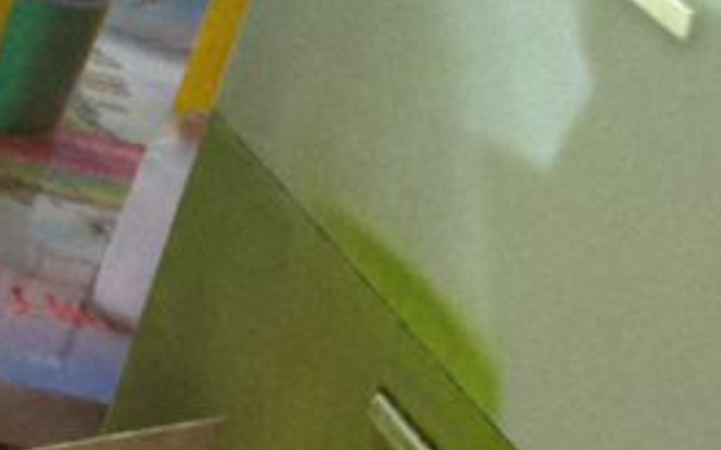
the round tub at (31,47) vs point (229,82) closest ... point (229,82)
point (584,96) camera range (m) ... 1.25
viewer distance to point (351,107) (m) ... 1.42
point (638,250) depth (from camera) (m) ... 1.20
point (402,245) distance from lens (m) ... 1.36
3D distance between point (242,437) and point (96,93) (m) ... 0.71
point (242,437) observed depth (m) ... 1.46
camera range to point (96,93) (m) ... 2.14
